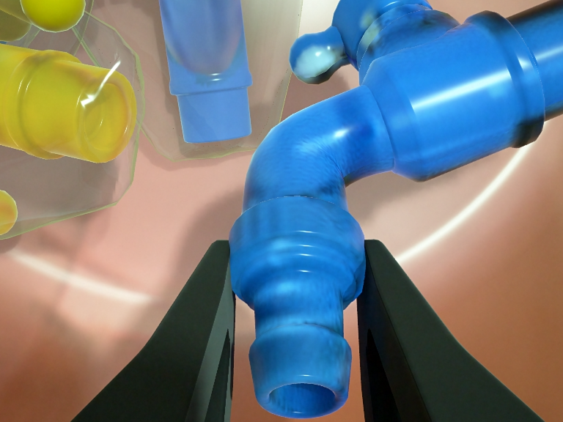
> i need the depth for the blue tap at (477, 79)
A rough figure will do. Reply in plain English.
The estimated depth of the blue tap at (477, 79) from the camera is 11 centimeters.
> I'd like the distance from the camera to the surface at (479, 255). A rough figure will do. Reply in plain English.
The depth of the surface at (479, 255) is 19 centimeters.
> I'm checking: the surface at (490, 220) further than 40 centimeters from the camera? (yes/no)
no
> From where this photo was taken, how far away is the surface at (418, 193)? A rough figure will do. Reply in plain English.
From the viewpoint of this photo, the surface at (418, 193) is 20 centimeters away.
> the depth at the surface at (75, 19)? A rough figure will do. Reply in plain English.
The surface at (75, 19) has a depth from the camera of 12 centimeters.
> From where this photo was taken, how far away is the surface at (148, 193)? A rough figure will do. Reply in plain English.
The range from the camera to the surface at (148, 193) is 19 centimeters.
